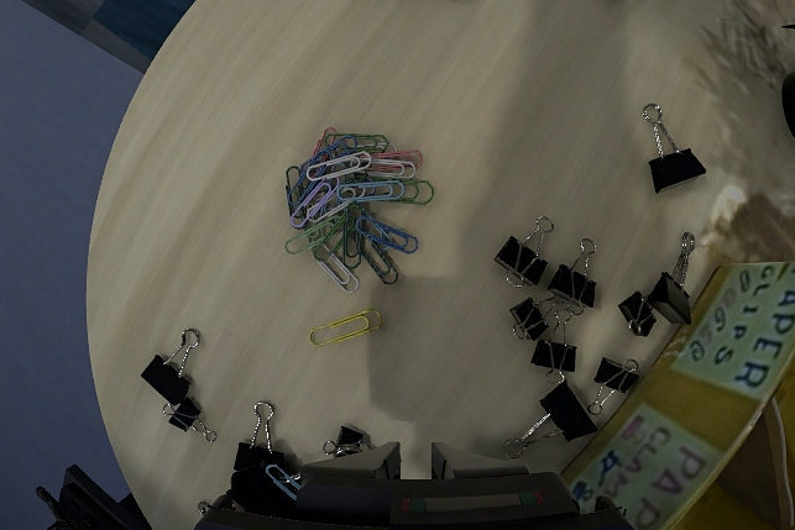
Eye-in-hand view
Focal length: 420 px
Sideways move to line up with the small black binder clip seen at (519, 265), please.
5.2 centimetres to the right
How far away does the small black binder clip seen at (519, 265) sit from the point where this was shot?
20.3 centimetres
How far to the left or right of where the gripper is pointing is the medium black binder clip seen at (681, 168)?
15.2 centimetres to the right
